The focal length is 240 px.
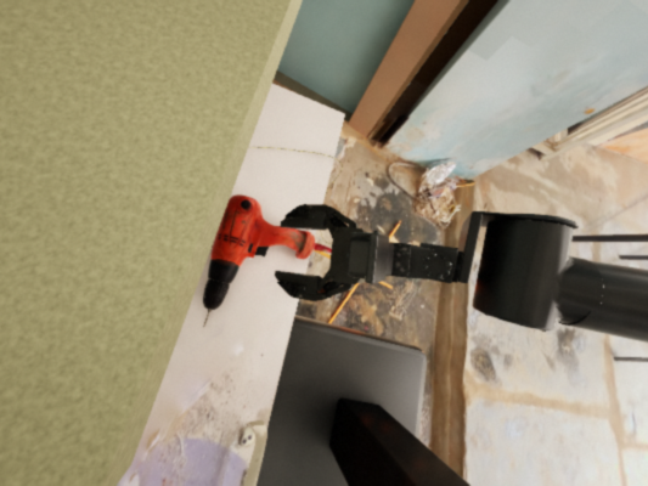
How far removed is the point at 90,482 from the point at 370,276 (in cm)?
21.1

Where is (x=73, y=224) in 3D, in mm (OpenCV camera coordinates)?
(-146, -11, 132)

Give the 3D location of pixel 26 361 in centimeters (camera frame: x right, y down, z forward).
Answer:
(-15.1, 6.0, 11.5)

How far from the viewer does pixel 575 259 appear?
0.849ft

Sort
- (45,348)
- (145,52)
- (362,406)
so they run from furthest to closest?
1. (362,406)
2. (145,52)
3. (45,348)

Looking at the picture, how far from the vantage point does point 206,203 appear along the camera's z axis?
0.156m

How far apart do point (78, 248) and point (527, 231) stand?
0.374 m

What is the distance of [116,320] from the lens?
129 millimetres

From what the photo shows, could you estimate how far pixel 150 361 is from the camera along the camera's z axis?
0.426 ft

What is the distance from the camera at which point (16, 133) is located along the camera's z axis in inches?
5.25

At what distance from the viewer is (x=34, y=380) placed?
0.376 feet

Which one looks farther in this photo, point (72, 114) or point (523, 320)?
point (523, 320)

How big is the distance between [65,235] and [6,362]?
0.067 meters

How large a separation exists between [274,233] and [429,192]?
1137 millimetres

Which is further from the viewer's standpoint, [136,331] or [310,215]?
[310,215]

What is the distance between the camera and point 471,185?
1419 mm

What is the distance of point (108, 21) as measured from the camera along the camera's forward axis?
16.2cm
